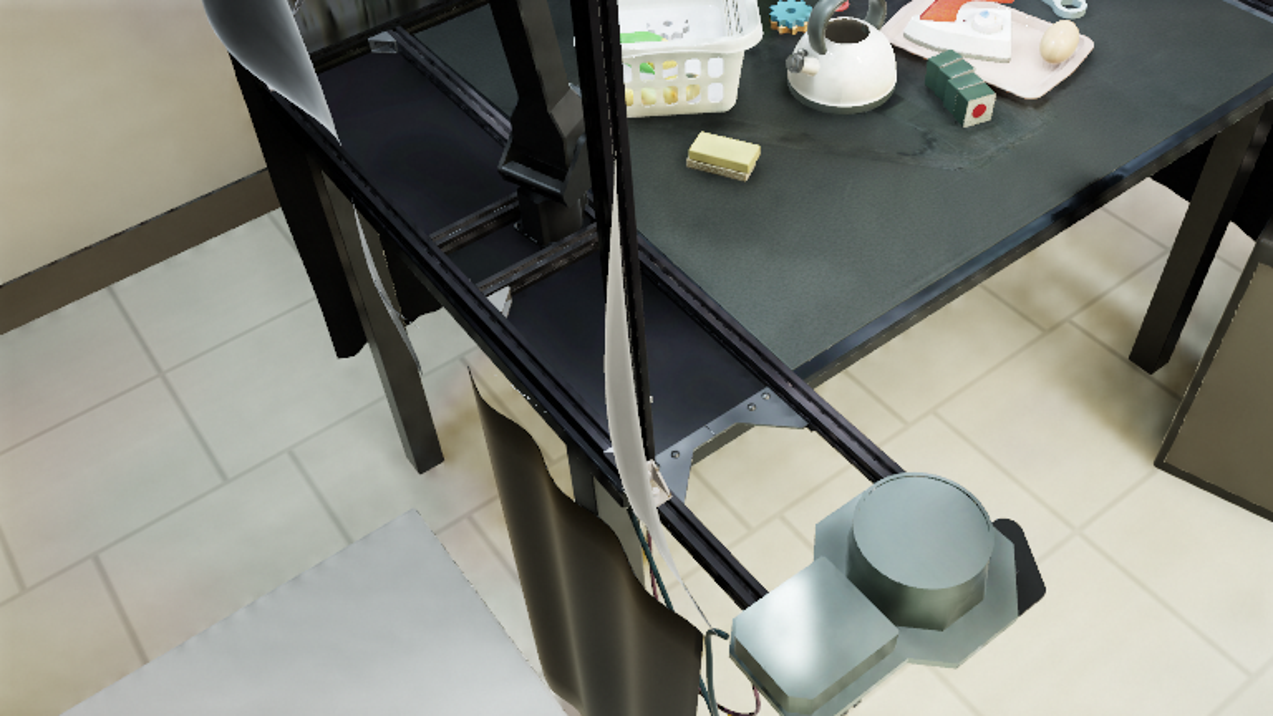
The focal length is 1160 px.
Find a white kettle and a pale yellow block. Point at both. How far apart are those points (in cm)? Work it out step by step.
White kettle: at (826, 77), depth ≈ 129.9 cm
Pale yellow block: at (738, 158), depth ≈ 123.8 cm
Difference across the image ≈ 14.5 cm
Depth difference = 129.9 - 123.8 = 6.1 cm
Total distance = √(difference across the image² + depth difference²) = √(14.5² + 6.1²) = 15.7 cm
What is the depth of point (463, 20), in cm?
149.6
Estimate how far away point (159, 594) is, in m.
1.83
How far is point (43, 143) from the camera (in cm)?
207.6
